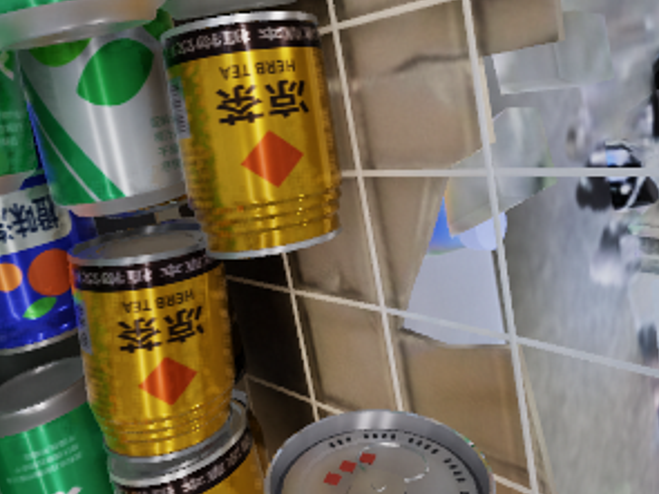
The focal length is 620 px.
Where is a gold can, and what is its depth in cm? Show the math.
Location: (242, 99)
Endpoints: (236, 15), (274, 254)
Size in pixels = √((274 − 236)² + (254 − 15)²) = 242 px
Actual size ≈ 9.1 cm
Depth = focal length × actual size / size in pixels = 620 × 9.1 / 242 = 23.3 cm
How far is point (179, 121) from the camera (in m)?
0.243
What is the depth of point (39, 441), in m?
0.274
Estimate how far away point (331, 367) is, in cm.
32.4
